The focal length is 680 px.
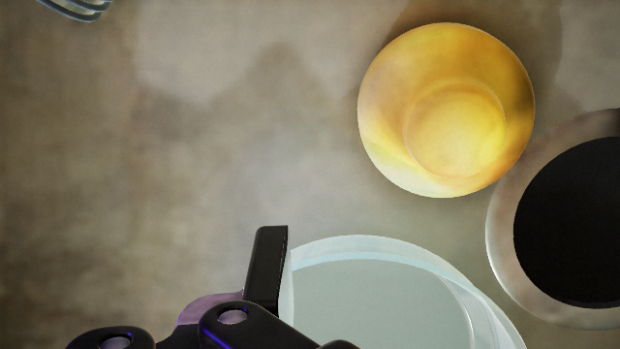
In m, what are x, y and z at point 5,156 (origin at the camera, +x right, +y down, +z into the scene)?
(-0.132, -0.008, 0.297)

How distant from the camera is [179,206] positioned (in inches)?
11.89

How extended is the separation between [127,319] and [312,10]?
0.545 feet

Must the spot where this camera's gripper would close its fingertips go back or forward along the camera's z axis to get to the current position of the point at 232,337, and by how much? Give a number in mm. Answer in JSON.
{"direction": "back", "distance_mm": 64}

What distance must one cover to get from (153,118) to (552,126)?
167mm

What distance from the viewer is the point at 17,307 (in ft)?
1.052

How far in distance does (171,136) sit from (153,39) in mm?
41

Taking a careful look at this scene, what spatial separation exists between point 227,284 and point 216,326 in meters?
0.206

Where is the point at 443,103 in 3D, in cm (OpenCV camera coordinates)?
(4.7, -2.5, 24.0)

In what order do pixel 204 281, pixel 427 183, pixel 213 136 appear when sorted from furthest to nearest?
pixel 204 281, pixel 213 136, pixel 427 183

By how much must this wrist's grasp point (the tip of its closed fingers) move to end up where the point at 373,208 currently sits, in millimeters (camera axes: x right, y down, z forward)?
(-11, 1, 129)

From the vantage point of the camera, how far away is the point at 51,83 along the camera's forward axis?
28.6 centimetres

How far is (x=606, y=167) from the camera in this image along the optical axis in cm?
31.0

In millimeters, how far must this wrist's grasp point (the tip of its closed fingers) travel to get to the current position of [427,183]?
98

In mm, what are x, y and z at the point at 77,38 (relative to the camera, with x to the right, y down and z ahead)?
(-95, -55, 279)

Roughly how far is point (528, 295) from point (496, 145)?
0.098 meters

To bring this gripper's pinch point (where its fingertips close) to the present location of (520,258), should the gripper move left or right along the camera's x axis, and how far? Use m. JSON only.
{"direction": "right", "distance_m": 0.058}

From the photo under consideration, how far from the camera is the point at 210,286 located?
1.032 ft

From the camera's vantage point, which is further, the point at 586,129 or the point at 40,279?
the point at 40,279

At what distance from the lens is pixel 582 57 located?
0.276 meters

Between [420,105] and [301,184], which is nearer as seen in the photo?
[420,105]

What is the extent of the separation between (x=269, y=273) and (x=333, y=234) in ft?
0.566

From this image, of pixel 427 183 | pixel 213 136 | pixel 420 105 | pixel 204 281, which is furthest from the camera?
pixel 204 281

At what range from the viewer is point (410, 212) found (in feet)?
0.985

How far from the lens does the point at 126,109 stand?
28.8 cm

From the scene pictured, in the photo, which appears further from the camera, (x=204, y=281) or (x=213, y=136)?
(x=204, y=281)

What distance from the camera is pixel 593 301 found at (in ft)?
1.046
